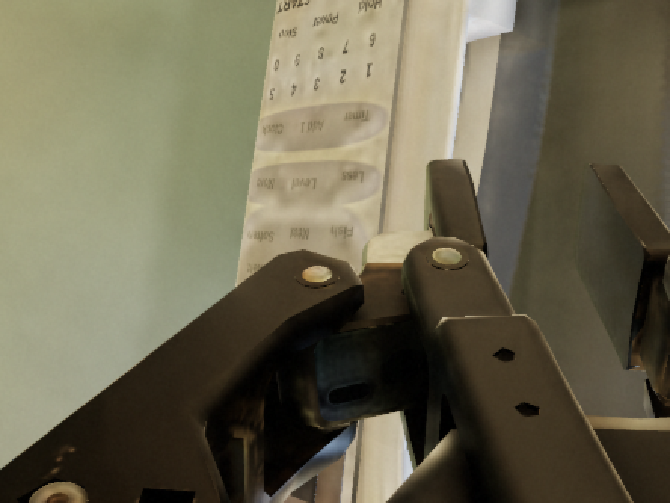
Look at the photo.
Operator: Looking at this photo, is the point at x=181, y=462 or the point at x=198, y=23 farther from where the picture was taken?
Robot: the point at x=198, y=23
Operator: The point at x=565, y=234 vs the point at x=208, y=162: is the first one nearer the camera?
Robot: yes
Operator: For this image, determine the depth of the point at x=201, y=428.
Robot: around 94 mm
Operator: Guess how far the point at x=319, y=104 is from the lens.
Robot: around 339 mm
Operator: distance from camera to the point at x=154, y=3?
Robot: around 482 mm
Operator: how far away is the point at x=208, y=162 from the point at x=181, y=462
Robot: around 428 mm
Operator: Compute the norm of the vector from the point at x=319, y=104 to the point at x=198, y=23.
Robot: around 192 mm
